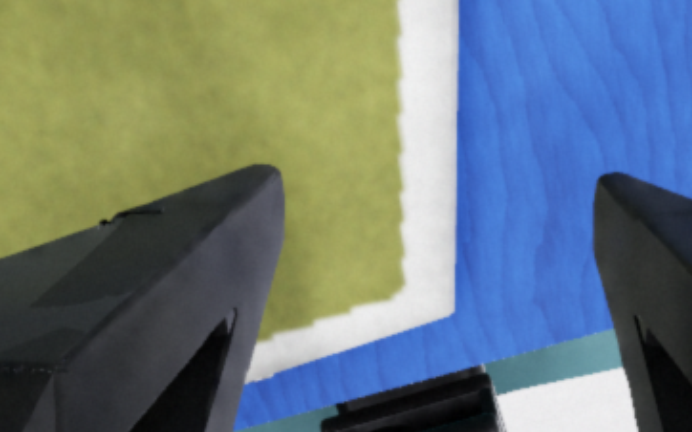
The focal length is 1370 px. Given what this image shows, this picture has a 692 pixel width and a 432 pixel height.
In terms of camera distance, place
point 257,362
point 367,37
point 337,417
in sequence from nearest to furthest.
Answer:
point 367,37
point 257,362
point 337,417

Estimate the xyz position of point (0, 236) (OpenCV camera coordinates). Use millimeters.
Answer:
(-47, 3, 193)

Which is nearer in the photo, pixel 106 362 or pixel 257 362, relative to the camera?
pixel 106 362

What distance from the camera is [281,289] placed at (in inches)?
7.99

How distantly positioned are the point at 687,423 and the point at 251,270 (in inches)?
1.99

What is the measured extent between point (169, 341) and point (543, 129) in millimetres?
90

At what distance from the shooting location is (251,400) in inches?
8.69

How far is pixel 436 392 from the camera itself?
0.293 meters

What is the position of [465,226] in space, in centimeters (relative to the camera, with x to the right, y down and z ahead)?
(1.8, 0.2, 20.5)

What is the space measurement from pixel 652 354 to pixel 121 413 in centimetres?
6.0

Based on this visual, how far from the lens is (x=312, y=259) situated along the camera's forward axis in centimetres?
20.0

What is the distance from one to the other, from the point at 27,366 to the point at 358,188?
0.337 feet

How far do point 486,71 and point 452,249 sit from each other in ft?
0.092

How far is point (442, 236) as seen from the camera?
0.200m

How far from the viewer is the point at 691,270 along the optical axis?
120 millimetres

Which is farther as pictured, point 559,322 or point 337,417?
point 337,417

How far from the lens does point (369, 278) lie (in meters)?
0.203

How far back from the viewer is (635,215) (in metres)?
0.142

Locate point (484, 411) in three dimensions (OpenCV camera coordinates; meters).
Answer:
(0.029, 0.041, 0.286)

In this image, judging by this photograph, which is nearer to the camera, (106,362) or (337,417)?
(106,362)

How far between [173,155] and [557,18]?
0.056m

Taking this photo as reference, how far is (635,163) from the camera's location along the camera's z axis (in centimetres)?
20.2

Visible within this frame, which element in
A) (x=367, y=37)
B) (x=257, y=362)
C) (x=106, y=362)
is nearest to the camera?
(x=106, y=362)
